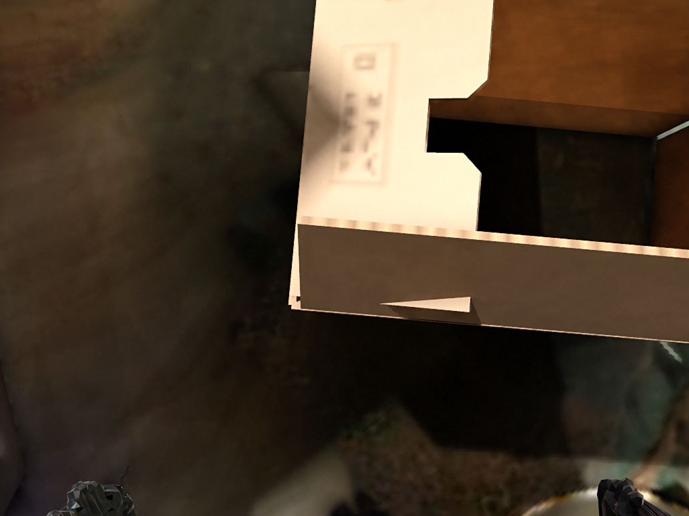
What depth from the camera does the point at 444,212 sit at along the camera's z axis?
0.895 feet

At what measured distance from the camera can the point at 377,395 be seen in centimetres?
54.8

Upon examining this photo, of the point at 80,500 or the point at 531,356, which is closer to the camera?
the point at 80,500

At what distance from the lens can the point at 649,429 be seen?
54.8 cm

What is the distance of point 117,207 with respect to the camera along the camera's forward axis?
55.3 cm

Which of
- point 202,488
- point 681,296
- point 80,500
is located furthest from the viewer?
point 202,488

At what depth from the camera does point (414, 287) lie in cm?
26.3

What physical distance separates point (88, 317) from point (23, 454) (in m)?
0.111

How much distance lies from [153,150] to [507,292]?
0.369 metres

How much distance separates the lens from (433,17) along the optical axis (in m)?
0.280

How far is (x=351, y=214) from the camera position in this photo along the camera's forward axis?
0.287 m

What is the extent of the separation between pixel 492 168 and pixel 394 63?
0.943ft

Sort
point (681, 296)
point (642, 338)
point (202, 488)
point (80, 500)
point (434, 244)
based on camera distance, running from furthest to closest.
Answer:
point (202, 488), point (642, 338), point (681, 296), point (434, 244), point (80, 500)

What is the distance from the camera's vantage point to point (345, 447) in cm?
54.7

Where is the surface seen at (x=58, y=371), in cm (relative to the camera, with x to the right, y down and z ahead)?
(-21.2, 8.4, 54.8)

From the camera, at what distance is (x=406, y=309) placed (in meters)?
0.283

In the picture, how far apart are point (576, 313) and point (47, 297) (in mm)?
414

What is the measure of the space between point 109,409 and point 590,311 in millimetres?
395

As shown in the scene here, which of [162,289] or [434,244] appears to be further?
[162,289]

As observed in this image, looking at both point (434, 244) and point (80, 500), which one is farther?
point (434, 244)

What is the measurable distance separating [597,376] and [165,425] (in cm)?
32.5

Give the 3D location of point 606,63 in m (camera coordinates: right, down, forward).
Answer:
(0.145, -0.107, 0.400)

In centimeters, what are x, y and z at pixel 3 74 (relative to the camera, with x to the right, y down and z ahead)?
(-25.8, -13.9, 55.7)
